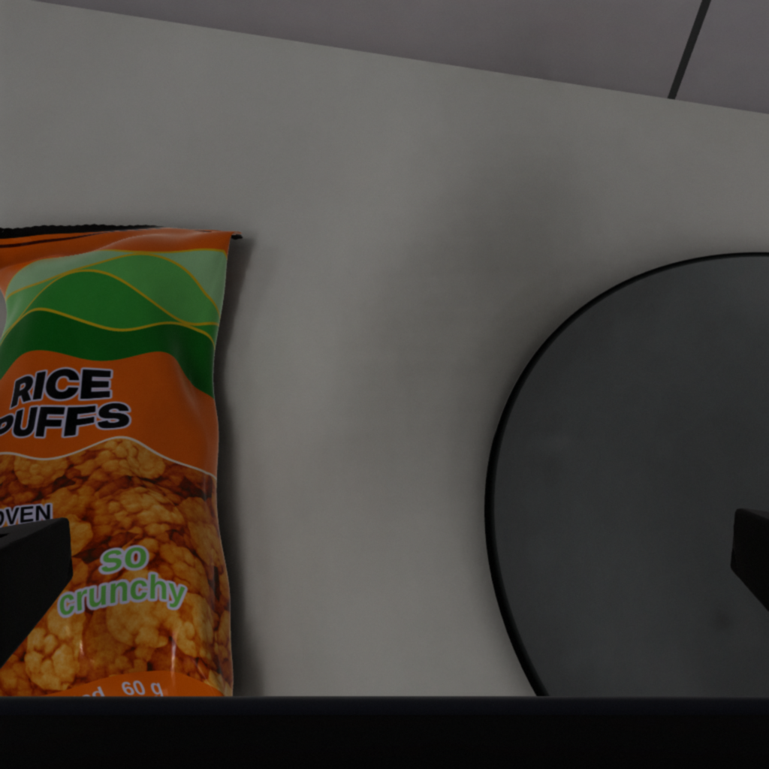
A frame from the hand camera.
Which is nearer to the fingertips of the gripper, pixel (556,552) or pixel (441,344)? Pixel (556,552).
How much more forward travel do the fingers need to be level with pixel (348,660)? Round it. ~5 inches.
Lining up with pixel (348,660) — what's the left/right and up/down move for the gripper? Round it. Left by 1 inch, down by 3 inches.
